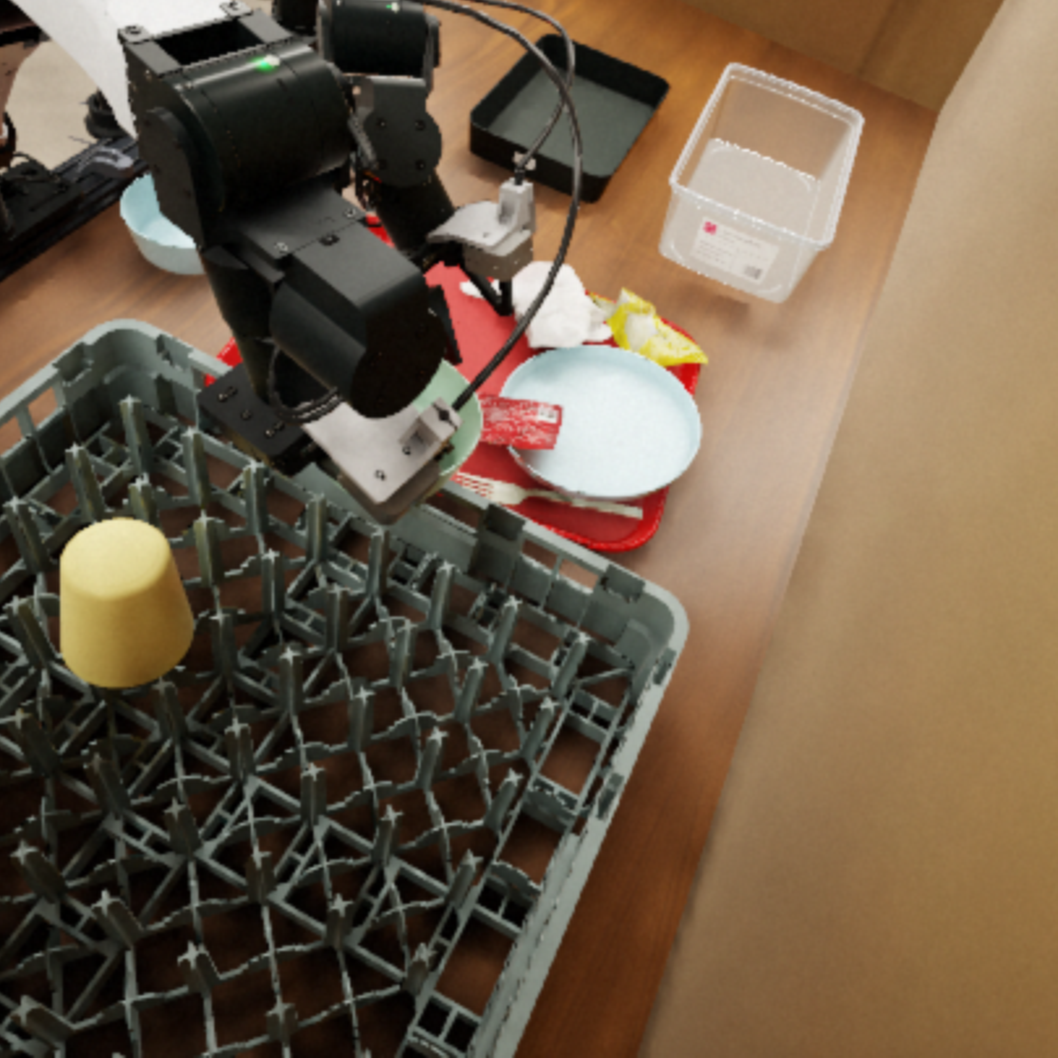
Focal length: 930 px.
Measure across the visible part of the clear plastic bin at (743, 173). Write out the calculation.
Real size ≈ 18.4 cm
Opposite edges: (681, 152), (838, 215)
Apparent size = √((838 - 681)² + (215 - 152)²) = 169 px
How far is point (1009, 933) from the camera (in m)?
0.25
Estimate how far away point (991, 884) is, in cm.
27.3
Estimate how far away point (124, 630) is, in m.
0.53
